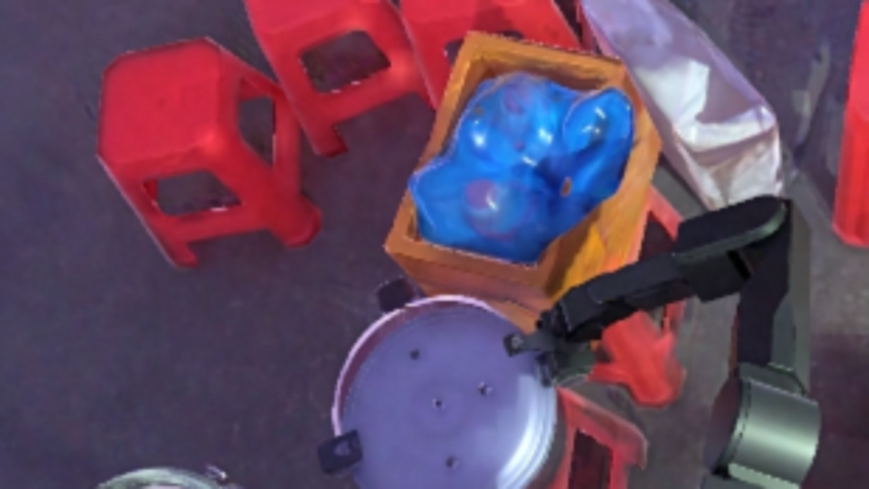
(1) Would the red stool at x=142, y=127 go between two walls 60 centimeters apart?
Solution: yes
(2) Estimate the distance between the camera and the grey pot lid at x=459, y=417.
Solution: 228 centimeters
